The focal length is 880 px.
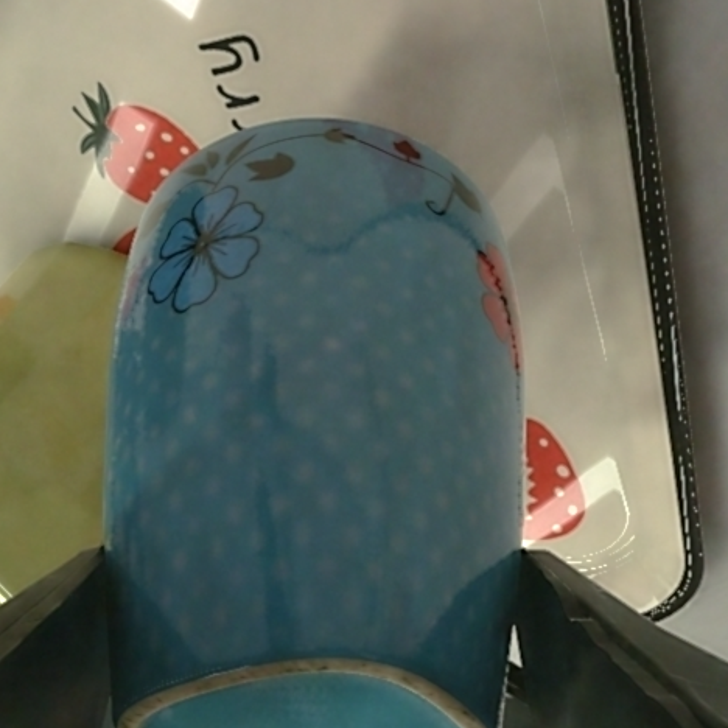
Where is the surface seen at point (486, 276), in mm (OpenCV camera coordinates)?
(22, -16, 159)

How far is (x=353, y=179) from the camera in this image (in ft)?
0.51

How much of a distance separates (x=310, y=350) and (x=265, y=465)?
0.02 metres

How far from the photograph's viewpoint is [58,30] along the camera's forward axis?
0.24m

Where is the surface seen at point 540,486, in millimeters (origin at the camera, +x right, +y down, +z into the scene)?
(61, 42, 304)

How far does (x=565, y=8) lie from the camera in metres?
0.20

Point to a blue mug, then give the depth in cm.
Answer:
[279,483], 11.9 cm

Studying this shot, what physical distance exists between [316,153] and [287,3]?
0.261 ft

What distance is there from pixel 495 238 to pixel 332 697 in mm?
94

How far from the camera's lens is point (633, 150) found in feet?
0.67

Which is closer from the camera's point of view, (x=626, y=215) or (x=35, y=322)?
(x=626, y=215)

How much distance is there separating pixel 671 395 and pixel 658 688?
16.5 centimetres

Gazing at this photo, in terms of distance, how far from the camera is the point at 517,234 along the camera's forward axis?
24.3 centimetres

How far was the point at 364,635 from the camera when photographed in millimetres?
108

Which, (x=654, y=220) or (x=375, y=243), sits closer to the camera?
(x=375, y=243)

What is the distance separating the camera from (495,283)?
16.1cm

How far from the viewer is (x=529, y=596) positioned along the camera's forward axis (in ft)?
0.45
